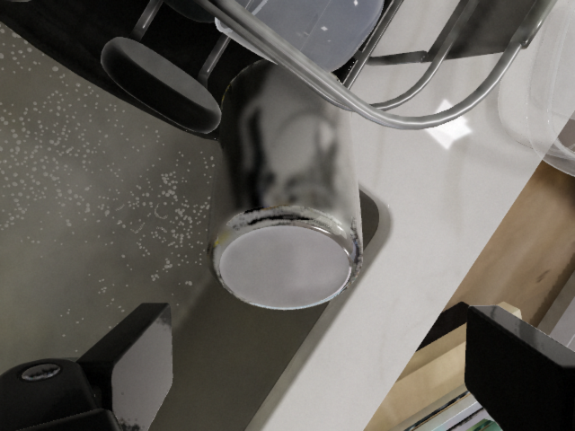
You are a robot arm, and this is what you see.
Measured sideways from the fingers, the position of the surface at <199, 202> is four inches to the left.
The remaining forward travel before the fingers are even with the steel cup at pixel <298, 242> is one inch.
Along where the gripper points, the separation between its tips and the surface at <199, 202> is fifteen inches.
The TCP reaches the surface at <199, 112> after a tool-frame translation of one inch to the left, two inches up and zero inches forward.
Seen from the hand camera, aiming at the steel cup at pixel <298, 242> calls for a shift up.
